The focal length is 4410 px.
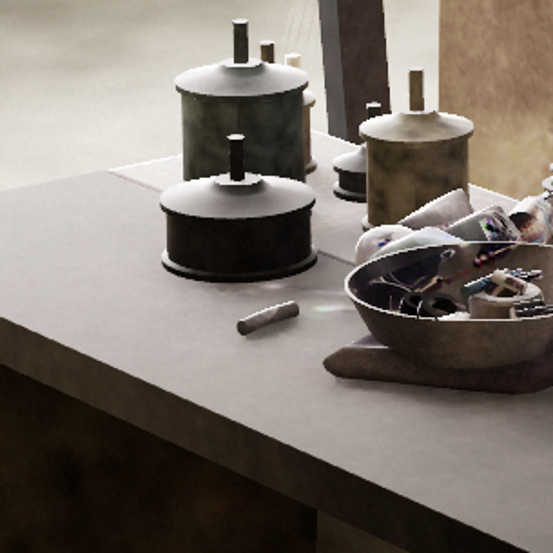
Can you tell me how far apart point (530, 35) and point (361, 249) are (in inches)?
42.97

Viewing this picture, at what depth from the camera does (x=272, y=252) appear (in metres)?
3.903

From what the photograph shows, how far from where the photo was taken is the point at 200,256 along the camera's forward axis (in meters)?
3.906

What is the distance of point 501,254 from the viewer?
3766 millimetres

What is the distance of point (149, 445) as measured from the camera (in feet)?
14.197

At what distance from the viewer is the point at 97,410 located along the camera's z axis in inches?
168.55

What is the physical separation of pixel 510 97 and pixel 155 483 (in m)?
0.815

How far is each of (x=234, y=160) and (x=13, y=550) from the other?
540 millimetres

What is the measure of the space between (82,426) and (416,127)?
50.5 cm

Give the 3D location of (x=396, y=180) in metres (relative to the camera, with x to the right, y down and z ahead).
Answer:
(0.108, -0.087, 3.997)

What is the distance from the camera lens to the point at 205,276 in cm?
390.3

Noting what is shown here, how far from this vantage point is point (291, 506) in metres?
4.447

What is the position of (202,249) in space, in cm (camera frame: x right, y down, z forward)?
(-6.6, -2.4, 390.3)

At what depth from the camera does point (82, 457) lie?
14.055ft

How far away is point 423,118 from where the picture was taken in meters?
4.005

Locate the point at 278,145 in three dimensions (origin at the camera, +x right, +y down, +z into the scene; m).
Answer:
(0.002, -0.119, 4.040)
